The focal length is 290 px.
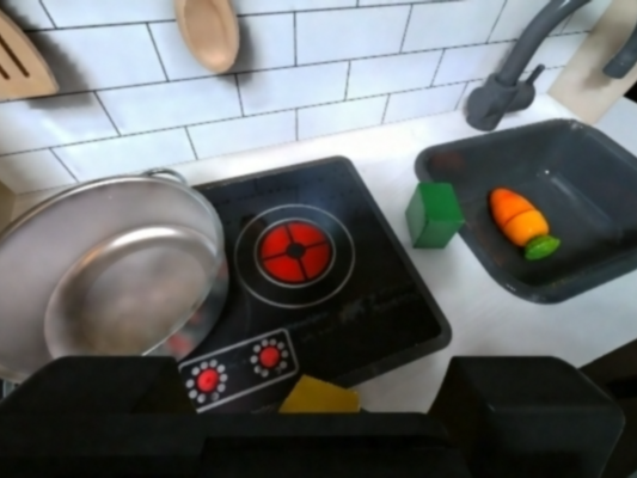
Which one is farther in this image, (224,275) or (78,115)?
(78,115)

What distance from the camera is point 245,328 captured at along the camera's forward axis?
0.190 m

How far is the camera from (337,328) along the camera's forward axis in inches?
7.57

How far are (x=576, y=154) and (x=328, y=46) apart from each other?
32.5 cm

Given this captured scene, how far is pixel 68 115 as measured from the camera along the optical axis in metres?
0.214

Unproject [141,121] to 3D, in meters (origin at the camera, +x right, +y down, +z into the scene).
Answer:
(-0.139, -0.093, 0.234)

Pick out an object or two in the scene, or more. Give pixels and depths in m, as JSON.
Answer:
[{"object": "tap lever", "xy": [530, 98], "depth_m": 0.309}, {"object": "tap spout", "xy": [545, 25], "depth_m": 0.247}, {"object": "silver pot", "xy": [19, 319], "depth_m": 0.163}, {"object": "green block", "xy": [439, 213], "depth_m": 0.208}, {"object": "wooden spoon", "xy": [212, 19], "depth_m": 0.181}]

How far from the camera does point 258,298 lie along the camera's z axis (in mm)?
201

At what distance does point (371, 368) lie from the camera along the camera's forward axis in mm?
179

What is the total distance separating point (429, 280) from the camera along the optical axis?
21.9cm

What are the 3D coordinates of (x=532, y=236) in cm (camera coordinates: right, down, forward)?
(21.2, -0.3, 28.8)

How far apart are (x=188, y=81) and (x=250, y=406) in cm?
22.8

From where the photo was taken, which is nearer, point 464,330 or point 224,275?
point 224,275

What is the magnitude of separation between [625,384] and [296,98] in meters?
0.940

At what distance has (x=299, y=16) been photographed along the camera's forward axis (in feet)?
0.702

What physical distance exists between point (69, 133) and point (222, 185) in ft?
0.372

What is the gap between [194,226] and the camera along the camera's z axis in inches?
8.49

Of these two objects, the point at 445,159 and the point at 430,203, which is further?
the point at 445,159
